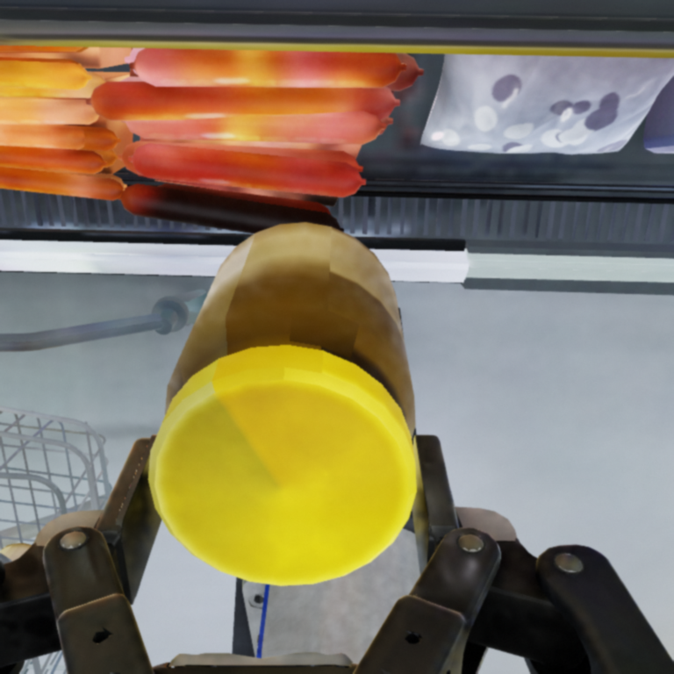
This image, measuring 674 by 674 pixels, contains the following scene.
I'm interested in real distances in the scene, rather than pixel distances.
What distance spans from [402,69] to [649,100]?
0.635 ft

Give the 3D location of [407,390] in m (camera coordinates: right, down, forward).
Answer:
(0.019, 0.014, 0.188)

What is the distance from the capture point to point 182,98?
0.499 meters

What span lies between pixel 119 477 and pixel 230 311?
5.0 cm

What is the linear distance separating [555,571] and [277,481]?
0.066 meters

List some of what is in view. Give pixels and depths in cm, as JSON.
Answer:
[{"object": "honey jar", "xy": [297, 304], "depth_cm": 18.0}, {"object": "metal shopping cart", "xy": [12, 538], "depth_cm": 82.4}]

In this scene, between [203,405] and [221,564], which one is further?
[221,564]

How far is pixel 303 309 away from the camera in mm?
179

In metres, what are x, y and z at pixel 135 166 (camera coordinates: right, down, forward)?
(-0.155, -0.131, 0.545)

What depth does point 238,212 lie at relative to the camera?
57.6 centimetres

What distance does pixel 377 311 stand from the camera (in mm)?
202

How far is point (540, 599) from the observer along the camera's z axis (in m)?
0.133

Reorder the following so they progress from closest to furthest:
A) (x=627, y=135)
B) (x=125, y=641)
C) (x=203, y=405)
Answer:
(x=125, y=641), (x=203, y=405), (x=627, y=135)

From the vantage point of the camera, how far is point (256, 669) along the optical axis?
0.117 m

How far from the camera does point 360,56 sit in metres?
0.476

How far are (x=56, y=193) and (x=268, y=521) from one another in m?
0.489

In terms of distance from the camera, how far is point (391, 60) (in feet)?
1.569

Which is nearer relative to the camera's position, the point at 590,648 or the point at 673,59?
the point at 590,648
